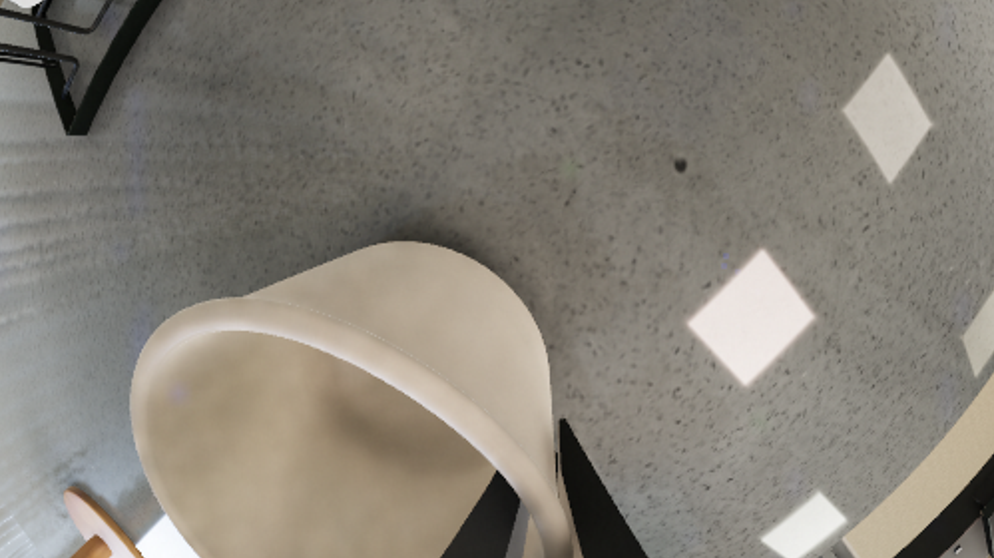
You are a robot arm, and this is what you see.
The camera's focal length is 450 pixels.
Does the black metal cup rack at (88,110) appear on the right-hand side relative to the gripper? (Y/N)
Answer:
N
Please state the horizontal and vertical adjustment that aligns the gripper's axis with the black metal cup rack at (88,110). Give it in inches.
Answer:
Move the gripper 9.1 in to the left and 2.9 in up.
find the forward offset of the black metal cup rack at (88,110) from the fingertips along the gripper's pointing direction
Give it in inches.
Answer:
About 3.4 in, forward only.
